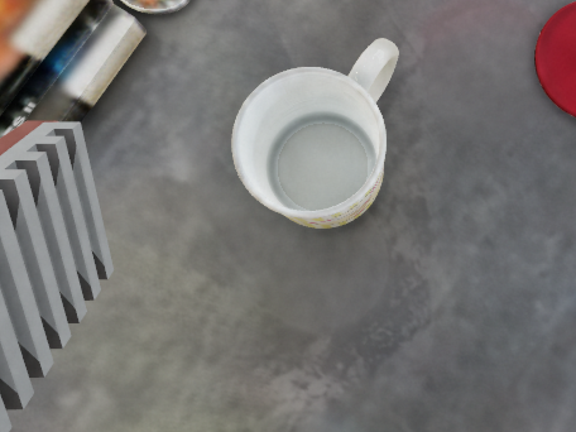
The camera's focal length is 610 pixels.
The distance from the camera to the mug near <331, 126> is 0.401 m.
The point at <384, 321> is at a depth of 0.394 m.
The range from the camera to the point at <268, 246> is 0.407 m.
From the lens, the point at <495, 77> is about 0.394 m away.
